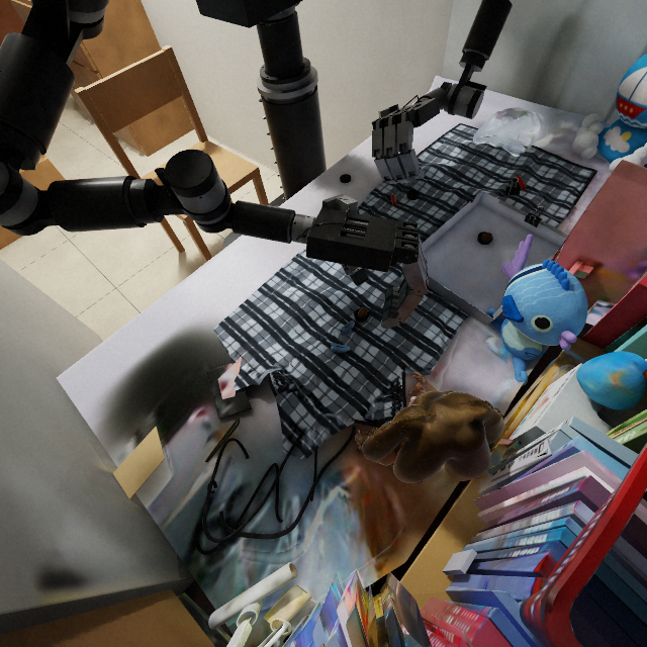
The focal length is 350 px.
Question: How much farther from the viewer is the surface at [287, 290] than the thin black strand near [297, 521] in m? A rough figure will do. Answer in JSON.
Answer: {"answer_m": 0.25}

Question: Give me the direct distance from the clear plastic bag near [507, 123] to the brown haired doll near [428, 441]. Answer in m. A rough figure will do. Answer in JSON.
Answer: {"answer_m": 1.01}

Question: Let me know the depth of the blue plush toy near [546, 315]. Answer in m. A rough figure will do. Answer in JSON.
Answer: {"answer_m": 0.53}

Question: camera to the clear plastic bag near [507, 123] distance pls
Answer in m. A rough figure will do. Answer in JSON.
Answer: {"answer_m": 1.00}

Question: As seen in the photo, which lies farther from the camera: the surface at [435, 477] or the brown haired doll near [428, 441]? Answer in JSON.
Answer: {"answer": "surface at [435, 477]"}

